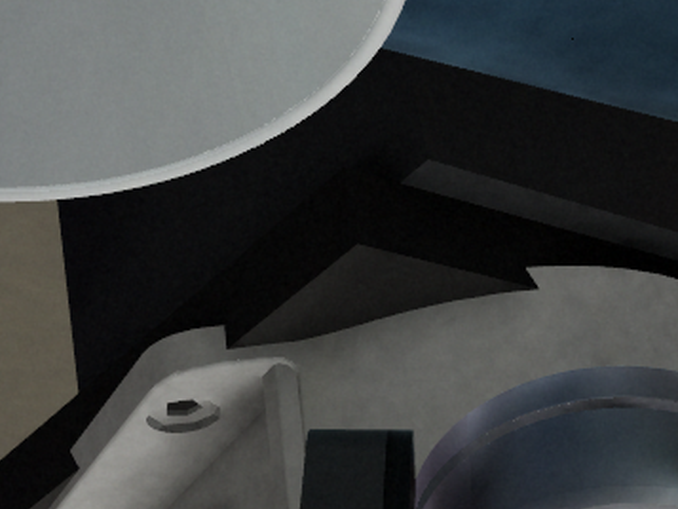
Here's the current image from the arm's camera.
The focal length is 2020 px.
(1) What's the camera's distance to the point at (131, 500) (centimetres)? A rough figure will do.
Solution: Approximately 49cm.
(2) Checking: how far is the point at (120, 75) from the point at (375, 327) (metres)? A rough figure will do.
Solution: Approximately 0.21m.
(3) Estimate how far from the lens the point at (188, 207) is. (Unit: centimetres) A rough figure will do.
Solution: Approximately 49cm.
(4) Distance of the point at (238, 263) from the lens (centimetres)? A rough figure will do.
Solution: Approximately 44cm.
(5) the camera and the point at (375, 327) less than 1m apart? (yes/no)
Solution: Yes.
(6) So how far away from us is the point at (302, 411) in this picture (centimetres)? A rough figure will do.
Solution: Approximately 44cm.
